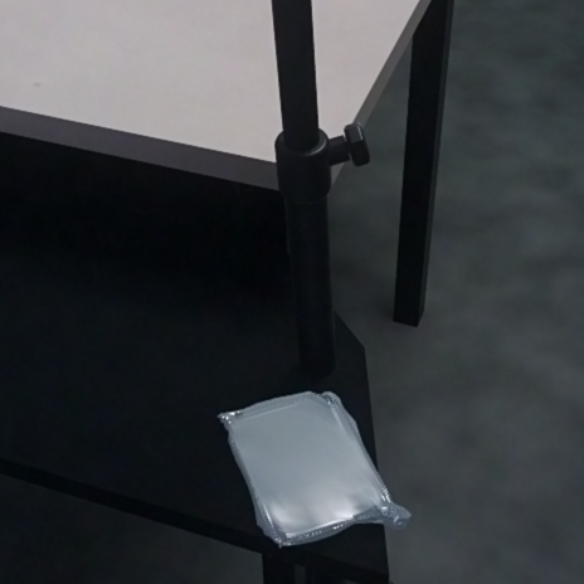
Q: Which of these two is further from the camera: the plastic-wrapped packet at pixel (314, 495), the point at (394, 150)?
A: point at (394, 150)
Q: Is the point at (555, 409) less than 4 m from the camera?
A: Yep
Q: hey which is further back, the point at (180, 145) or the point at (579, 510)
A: point at (579, 510)
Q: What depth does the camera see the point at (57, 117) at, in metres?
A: 0.86
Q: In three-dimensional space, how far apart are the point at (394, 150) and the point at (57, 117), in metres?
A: 1.28
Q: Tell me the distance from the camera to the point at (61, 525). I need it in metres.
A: 1.49
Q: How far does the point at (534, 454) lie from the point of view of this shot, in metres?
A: 1.57
